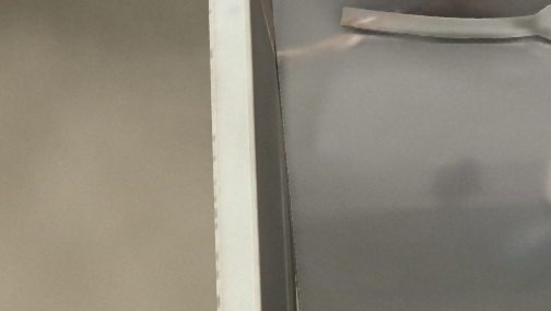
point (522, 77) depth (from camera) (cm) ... 50.5
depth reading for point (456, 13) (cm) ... 51.7
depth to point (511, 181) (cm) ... 49.6
